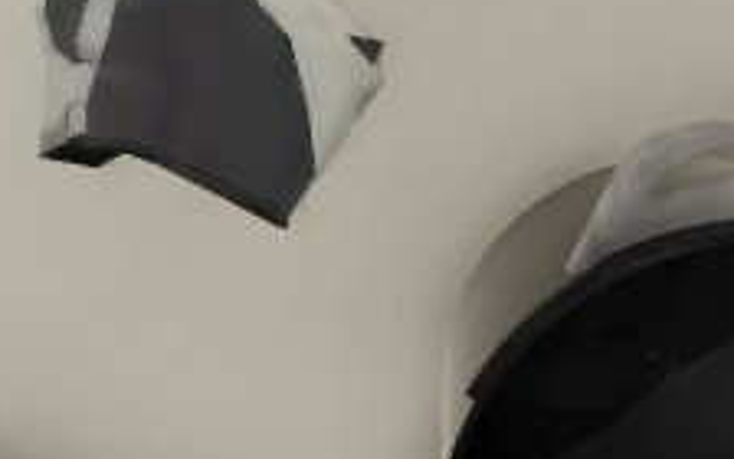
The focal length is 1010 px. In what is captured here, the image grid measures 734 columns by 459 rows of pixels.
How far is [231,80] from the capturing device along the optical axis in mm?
240

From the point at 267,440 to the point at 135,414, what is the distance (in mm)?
35

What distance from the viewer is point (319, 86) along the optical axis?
240 millimetres

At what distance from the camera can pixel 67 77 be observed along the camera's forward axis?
0.243 metres

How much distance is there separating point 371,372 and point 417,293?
25 millimetres

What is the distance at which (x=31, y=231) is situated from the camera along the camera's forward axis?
0.841 ft

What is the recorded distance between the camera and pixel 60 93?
0.244m

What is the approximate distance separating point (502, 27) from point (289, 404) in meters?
0.111

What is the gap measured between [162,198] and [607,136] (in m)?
0.110

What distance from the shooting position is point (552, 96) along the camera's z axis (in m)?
0.240

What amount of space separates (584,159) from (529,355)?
0.053 m

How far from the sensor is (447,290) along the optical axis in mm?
255

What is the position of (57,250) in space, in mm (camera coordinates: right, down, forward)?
(-77, 5, 258)

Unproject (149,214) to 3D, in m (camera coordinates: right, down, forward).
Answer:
(-0.054, -0.004, 0.254)

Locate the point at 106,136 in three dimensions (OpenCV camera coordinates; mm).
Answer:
(-62, -22, 245)

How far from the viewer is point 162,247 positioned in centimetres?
25.6

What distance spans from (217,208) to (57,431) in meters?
0.076

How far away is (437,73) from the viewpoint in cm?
24.0
